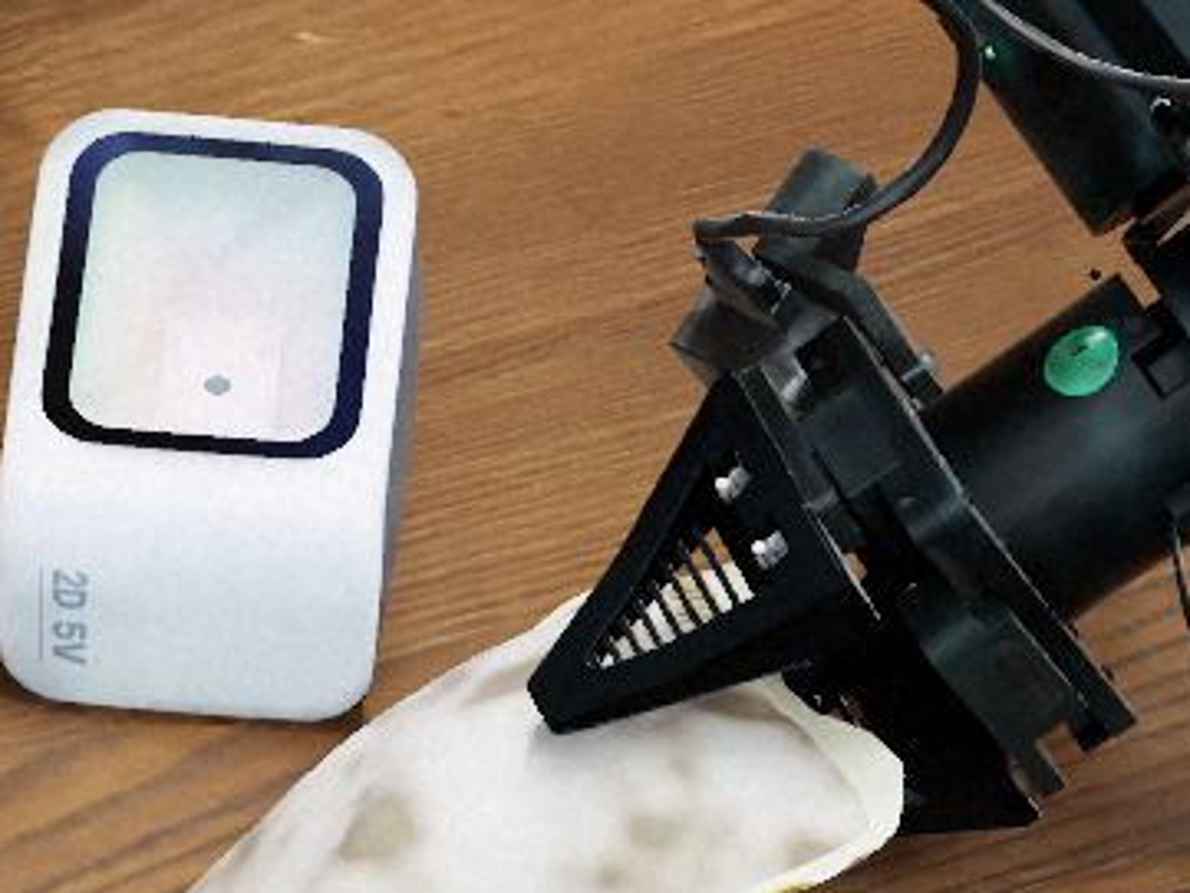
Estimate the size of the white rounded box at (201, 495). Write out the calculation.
Physical size ≈ 13.9 cm
Opposite edges: (180, 711), (239, 118)
Size in pixels = √((239 - 180)² + (711 - 118)²) = 596 px
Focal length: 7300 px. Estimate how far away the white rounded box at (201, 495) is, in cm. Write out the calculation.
Distance from the camera = focal length · physical size / size in pixels = 7300 · 13.9 / 596 = 170.3 cm
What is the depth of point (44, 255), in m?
1.689
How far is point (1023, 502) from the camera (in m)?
1.554
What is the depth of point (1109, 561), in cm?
156.2
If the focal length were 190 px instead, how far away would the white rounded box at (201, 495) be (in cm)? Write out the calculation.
Distance from the camera = focal length · physical size / size in pixels = 190 · 13.9 / 596 = 4.4 cm
